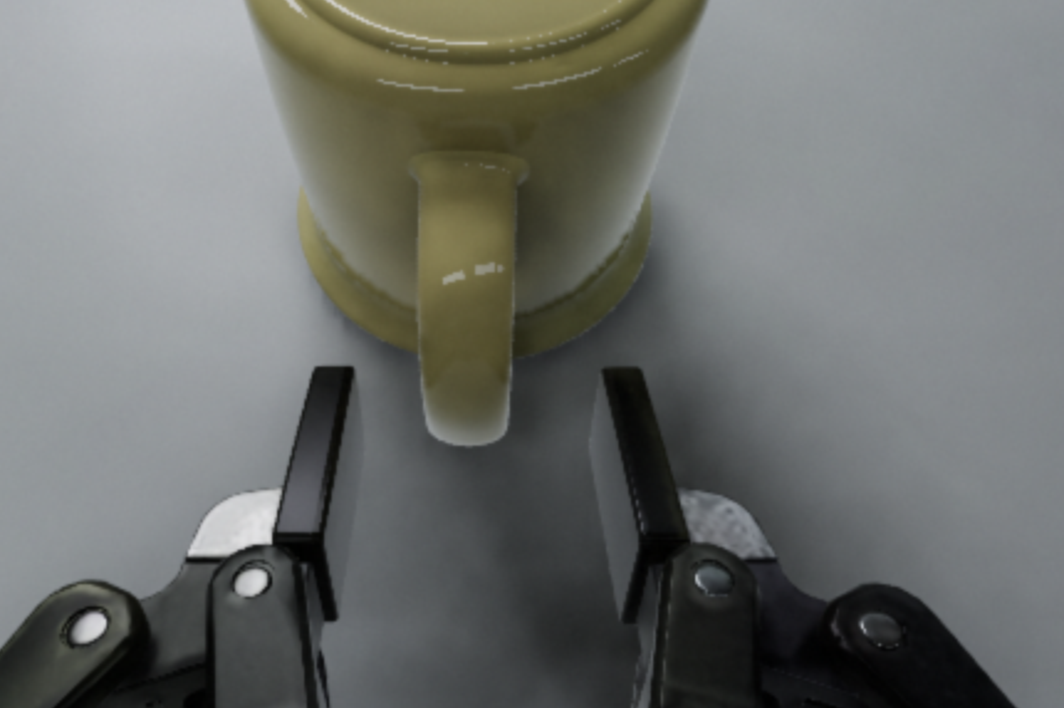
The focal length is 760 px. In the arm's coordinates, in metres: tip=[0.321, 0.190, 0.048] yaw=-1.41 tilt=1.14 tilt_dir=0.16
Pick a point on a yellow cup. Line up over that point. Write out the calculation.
Yellow cup: at (513, 60)
Going straight down, the gripper lands at: (478, 433)
Error right in the picture ~ 0.005 m
Error up in the picture ~ 0.037 m
Picture right, in the arm's axes = (cos(yaw), sin(yaw)) = (cos(-1.41), sin(-1.41)) = (0.160, -0.987)
Picture up, in the arm's axes = (-sin(yaw), cos(yaw)) = (0.987, 0.160)
Move = error right * picture right + error up * picture up = 0.005 * (0.160, -0.987) + 0.037 * (0.987, 0.160) = (0.037, 0.001) m
Goal = tip + move = (0.321, 0.190) + (0.037, 0.001) = (0.358, 0.191) m
Length of the move = sqrt(0.037**2 + 0.001**2) = 0.037 m
Lined up already (within 0.02 m)? 0.037 >= 0.02, so no
